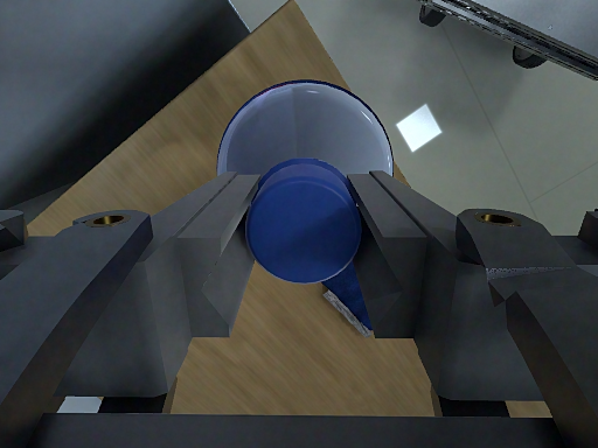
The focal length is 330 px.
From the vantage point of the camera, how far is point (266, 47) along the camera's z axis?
0.373 metres

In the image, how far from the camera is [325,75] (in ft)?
1.263

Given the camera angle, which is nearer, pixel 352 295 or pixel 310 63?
pixel 310 63

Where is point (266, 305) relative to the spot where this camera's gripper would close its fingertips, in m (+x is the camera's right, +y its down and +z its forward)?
(-0.050, 0.128, 0.388)

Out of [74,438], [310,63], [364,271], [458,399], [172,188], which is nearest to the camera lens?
[74,438]

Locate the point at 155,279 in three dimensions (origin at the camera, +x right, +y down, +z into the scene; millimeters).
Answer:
(-21, 8, 50)

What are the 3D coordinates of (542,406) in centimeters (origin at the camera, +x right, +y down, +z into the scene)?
(43.1, 32.4, 58.8)

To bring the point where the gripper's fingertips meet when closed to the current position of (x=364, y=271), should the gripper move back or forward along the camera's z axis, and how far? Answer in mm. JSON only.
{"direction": "back", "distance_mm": 32}

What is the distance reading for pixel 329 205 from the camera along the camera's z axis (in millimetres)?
84

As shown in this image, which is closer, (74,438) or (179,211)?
(74,438)

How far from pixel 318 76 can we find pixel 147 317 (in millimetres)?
387

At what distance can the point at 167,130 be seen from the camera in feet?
1.327

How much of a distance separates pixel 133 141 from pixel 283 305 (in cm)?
30.1

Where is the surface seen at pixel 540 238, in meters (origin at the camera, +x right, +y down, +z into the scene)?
(0.030, 0.002, 0.041)

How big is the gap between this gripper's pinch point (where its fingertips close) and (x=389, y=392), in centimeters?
56.6

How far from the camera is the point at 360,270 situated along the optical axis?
0.083 m

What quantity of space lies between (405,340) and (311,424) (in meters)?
0.561

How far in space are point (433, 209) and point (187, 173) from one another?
1.310 feet

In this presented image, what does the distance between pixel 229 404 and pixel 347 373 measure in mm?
211

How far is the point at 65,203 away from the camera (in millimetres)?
437

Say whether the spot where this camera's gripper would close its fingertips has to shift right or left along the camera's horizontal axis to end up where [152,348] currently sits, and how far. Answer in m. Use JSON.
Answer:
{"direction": "left", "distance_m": 0.024}

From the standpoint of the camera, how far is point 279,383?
0.558 metres

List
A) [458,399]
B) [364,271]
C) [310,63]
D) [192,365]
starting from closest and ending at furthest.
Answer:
[458,399] → [364,271] → [310,63] → [192,365]

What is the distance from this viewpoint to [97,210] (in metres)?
0.441

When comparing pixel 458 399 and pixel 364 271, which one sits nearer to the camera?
pixel 458 399

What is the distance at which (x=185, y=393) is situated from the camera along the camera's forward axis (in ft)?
1.847

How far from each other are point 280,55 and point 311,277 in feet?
1.159
